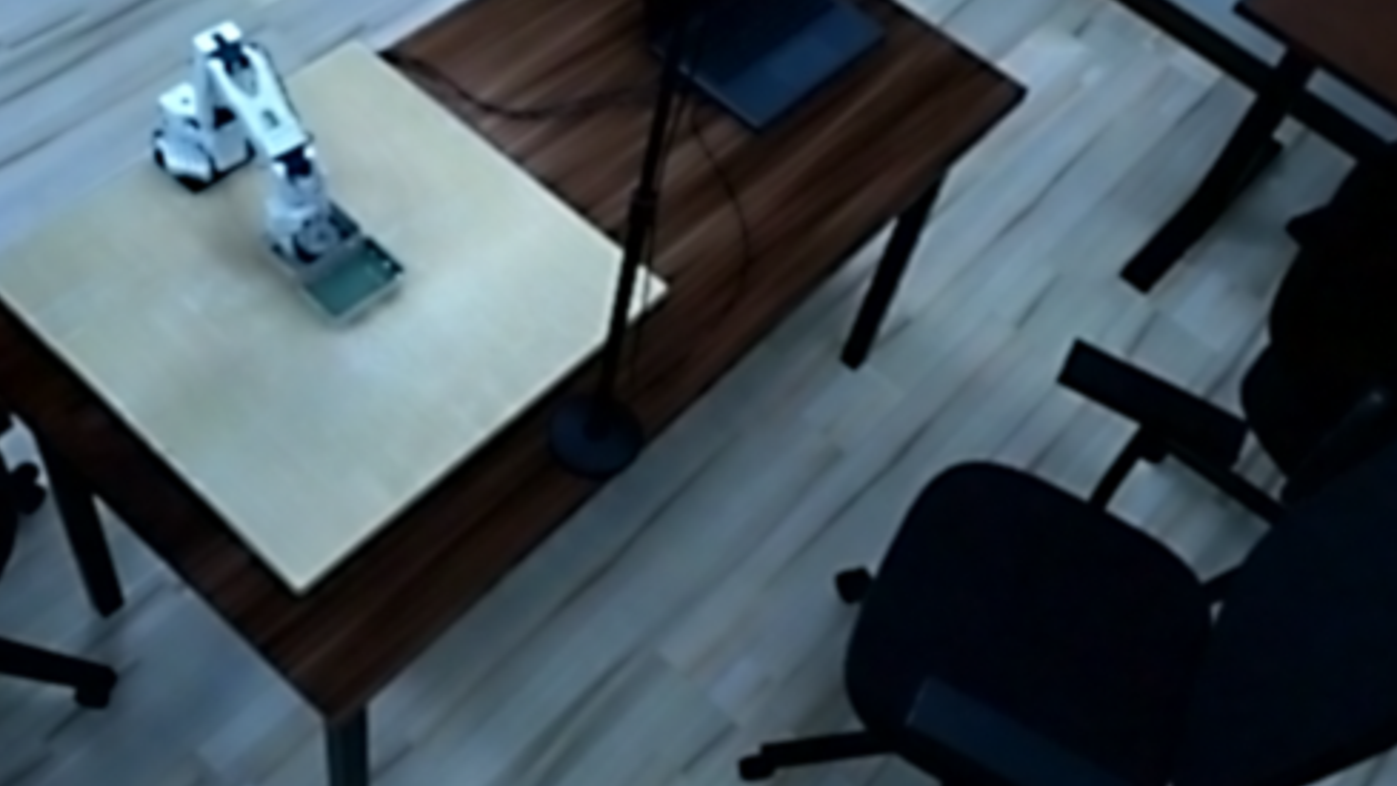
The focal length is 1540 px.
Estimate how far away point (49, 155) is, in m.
2.943
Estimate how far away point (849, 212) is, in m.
2.159
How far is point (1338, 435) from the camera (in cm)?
217.4
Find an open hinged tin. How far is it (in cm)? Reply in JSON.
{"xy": [349, 275], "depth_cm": 193.2}
